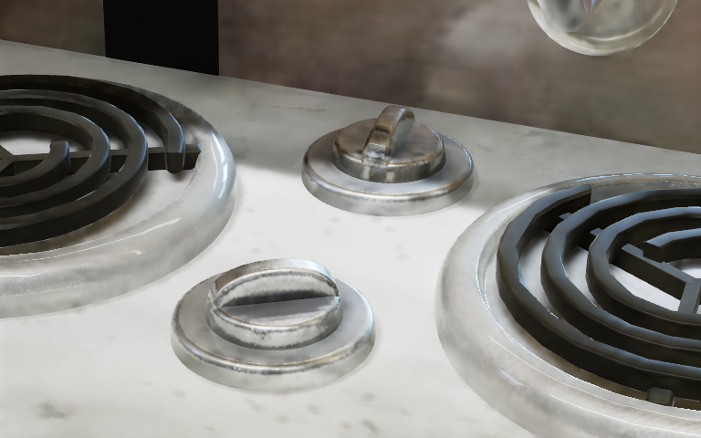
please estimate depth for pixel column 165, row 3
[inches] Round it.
21 in.

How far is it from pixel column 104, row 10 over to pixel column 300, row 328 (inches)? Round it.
8 in.

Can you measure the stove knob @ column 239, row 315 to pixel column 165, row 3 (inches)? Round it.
7 in.

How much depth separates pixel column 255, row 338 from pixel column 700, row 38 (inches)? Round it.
4 in.

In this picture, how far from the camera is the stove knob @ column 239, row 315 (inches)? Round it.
15 in.

